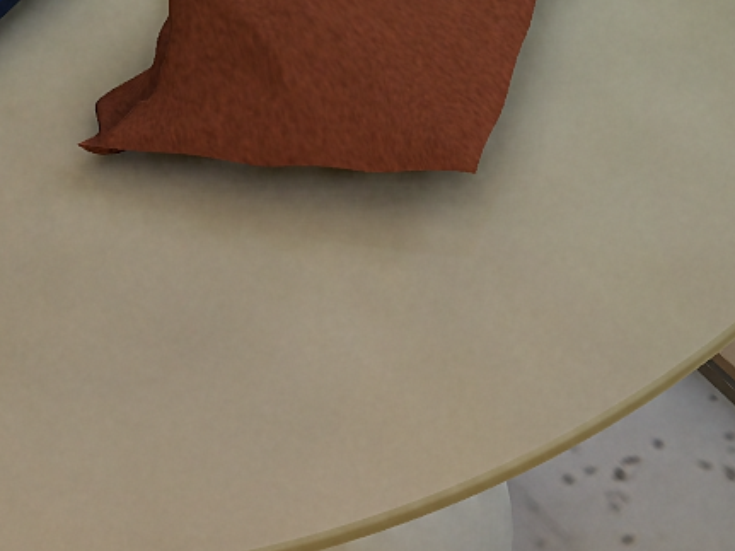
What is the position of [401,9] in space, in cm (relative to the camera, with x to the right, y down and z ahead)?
(1.1, -8.8, 37.7)

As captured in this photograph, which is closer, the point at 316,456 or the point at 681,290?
the point at 316,456

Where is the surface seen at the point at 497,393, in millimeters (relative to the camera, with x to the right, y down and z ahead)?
(37, 34, 326)

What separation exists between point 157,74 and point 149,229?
0.062 m

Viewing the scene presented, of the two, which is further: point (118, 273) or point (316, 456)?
point (118, 273)

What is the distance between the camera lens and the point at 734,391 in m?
1.138

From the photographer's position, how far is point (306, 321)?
345mm

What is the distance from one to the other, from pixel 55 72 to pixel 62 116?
24 mm

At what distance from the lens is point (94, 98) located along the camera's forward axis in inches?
16.13

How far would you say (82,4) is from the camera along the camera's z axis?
1.452ft

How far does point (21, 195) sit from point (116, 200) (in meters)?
0.034

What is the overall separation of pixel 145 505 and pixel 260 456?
3.4 cm

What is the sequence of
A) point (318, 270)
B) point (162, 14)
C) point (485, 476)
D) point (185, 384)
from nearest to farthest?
point (485, 476) < point (185, 384) < point (318, 270) < point (162, 14)

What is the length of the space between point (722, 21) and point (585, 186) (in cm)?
9.7

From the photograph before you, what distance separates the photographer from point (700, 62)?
404mm

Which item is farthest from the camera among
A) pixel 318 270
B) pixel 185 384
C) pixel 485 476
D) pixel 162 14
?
pixel 162 14

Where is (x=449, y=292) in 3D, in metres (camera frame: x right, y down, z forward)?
(0.025, 0.005, 0.349)

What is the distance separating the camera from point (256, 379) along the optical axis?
0.333 metres

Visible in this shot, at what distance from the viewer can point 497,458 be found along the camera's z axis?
0.314m

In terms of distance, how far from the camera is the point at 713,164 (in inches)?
14.73

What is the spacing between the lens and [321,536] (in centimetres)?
30.3

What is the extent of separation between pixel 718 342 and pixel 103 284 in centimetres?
18.8

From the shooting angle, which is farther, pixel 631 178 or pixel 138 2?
pixel 138 2
